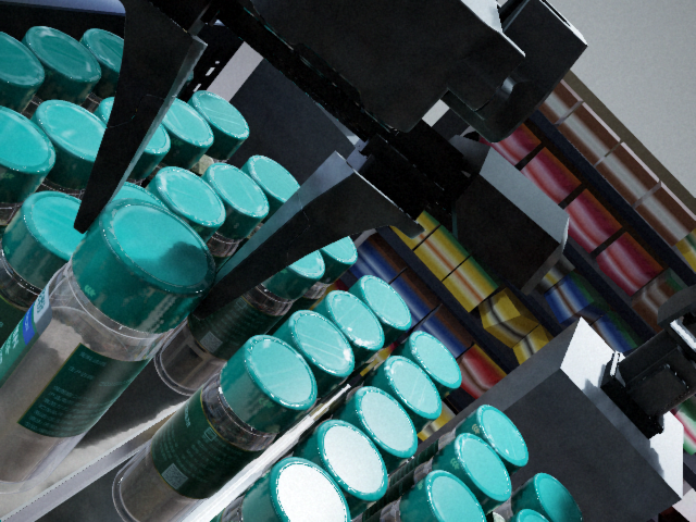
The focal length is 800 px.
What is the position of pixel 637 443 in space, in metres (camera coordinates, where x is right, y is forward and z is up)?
(0.237, 0.653, -0.149)

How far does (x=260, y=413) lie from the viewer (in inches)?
13.65

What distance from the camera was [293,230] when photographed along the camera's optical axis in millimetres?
246

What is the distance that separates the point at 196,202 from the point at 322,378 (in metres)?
0.109

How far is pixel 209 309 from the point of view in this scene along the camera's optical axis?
0.840 ft

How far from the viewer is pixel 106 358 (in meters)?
0.251

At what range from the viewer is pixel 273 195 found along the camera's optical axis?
0.465 metres

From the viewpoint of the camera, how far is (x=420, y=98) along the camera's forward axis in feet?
0.582

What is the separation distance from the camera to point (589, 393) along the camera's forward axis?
0.656m

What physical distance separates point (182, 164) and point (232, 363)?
14.5 cm

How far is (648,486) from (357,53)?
57.6 cm

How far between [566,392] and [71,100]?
443 millimetres

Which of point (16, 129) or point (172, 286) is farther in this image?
point (16, 129)

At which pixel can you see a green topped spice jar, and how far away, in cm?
[87, 344], 24.7 cm

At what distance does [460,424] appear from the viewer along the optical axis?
0.468m

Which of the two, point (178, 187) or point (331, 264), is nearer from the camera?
point (178, 187)

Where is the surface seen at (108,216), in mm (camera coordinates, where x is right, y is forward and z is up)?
(-73, 243, 13)

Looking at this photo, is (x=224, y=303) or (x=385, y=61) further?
(x=224, y=303)
